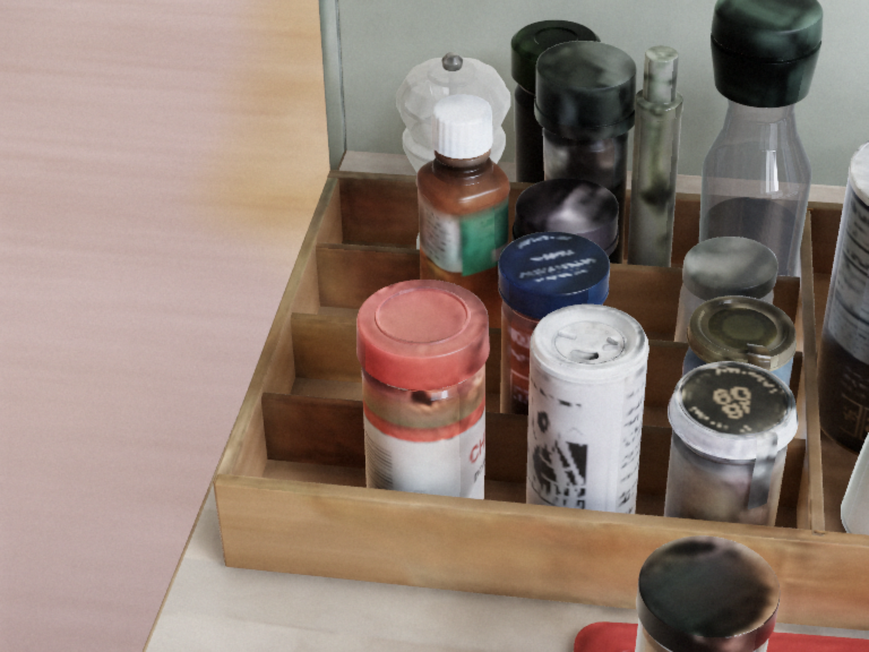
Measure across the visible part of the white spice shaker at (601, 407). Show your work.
Physical size ≈ 4.8 cm
Edge pixels: (528, 402), (642, 411)
Size in pixels = √((642 − 528)² + (411 − 402)²) = 114 px
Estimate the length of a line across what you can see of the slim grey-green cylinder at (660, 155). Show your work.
Physical size ≈ 2.3 cm
Edge pixels: (632, 154), (678, 157)
Size in pixels = √((678 − 632)² + (157 − 154)²) = 46 px
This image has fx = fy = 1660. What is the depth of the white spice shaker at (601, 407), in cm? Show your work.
Depth = focal length × physical size ÷ size in pixels = 1660 × 4.8 ÷ 114 = 69.9 cm
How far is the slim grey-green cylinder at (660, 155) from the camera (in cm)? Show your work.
Depth = focal length × physical size ÷ size in pixels = 1660 × 2.3 ÷ 46 = 83.0 cm
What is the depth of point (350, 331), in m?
0.83
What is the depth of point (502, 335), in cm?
76.7
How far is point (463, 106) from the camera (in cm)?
78.4
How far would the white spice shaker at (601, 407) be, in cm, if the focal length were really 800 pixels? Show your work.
Depth = focal length × physical size ÷ size in pixels = 800 × 4.8 ÷ 114 = 33.7 cm
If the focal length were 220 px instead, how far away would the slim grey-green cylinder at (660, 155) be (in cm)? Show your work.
Depth = focal length × physical size ÷ size in pixels = 220 × 2.3 ÷ 46 = 11.0 cm
